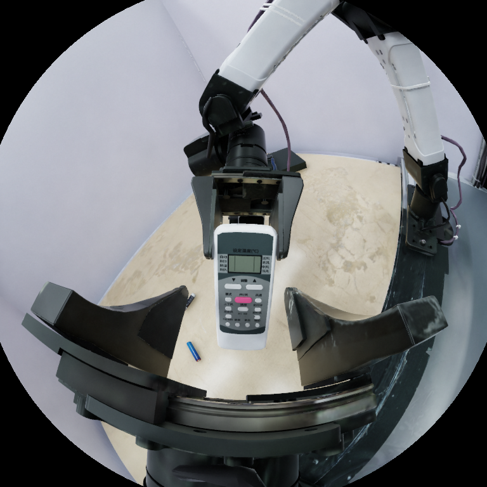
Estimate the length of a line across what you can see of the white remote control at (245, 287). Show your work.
Real size ≈ 5.2 cm
Edges: (214, 287), (273, 287)
Size in the image = 273 − 214 = 59 px
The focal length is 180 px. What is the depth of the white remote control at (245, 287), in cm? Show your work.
Distance = focal length × real size / size in the image = 180 × 5.2 / 59 = 15.9 cm
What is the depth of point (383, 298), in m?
0.22
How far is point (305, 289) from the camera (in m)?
0.30
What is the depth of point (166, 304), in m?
0.11
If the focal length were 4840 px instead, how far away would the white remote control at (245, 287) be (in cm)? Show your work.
Distance = focal length × real size / size in the image = 4840 × 5.2 / 59 = 426.6 cm
